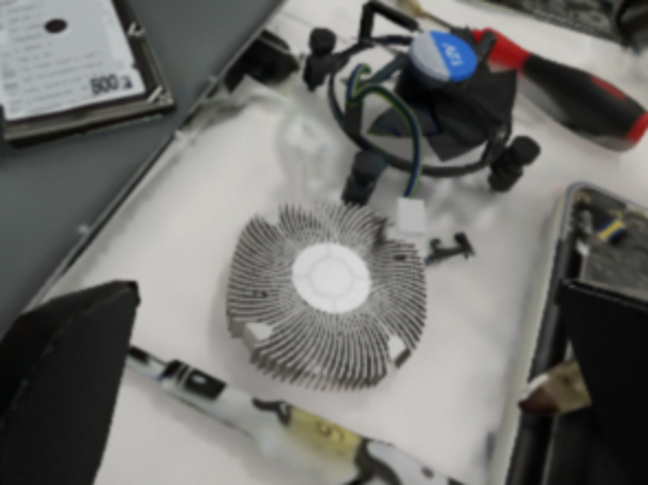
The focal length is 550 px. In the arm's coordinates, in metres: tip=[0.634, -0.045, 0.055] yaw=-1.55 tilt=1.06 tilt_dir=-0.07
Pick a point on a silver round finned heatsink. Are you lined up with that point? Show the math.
Silver round finned heatsink: at (356, 292)
Spot straight below the gripper: (282, 422)
Gap right in the image ≈ 0.029 m
Gap up in the image ≈ 0.053 m
Image right, in the arm's axes = (cos(yaw), sin(yaw)) = (cos(-1.55), sin(-1.55)) = (0.021, -1.000)
Image up, in the arm's axes = (-sin(yaw), cos(yaw)) = (1.000, 0.021)
Move = gap right × image right + gap up × image up = 0.029 × (0.021, -1.000) + 0.053 × (1.000, 0.021) = (0.054, -0.028) m
Target = tip + move = (0.634, -0.045) + (0.054, -0.028) = (0.688, -0.073) m
Length of the move = √(0.054² + (-0.028)²) = 0.061 m
Lined up (within 0.02 m)? 0.061 ≥ 0.02, so no
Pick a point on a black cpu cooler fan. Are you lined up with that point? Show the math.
Black cpu cooler fan: at (444, 84)
Spot straight below the gripper: (282, 422)
Gap right in the image ≈ 0.065 m
Gap up in the image ≈ 0.144 m
Image right, in the arm's axes = (cos(yaw), sin(yaw)) = (cos(-1.55), sin(-1.55)) = (0.021, -1.000)
Image up, in the arm's axes = (-sin(yaw), cos(yaw)) = (1.000, 0.021)
Move = gap right × image right + gap up × image up = 0.065 × (0.021, -1.000) + 0.144 × (1.000, 0.021) = (0.145, -0.062) m
Target = tip + move = (0.634, -0.045) + (0.145, -0.062) = (0.779, -0.107) m
Length of the move = √(0.145² + (-0.062)²) = 0.158 m
Lined up (within 0.02 m)? 0.158 ≥ 0.02, so no
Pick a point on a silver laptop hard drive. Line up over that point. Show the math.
Silver laptop hard drive: at (69, 38)
Spot straight below the gripper: (282, 422)
Gap right in the image ≈ -0.105 m
Gap up in the image ≈ 0.158 m
Image right, in the arm's axes = (cos(yaw), sin(yaw)) = (cos(-1.55), sin(-1.55)) = (0.021, -1.000)
Image up, in the arm's axes = (-sin(yaw), cos(yaw)) = (1.000, 0.021)
Move = gap right × image right + gap up × image up = -0.105 × (0.021, -1.000) + 0.158 × (1.000, 0.021) = (0.156, 0.108) m
Target = tip + move = (0.634, -0.045) + (0.156, 0.108) = (0.790, 0.063) m
Length of the move = √(0.156² + 0.108²) = 0.190 m
Lined up before the move (within 0.02 m)? 0.190 ≥ 0.02, so no
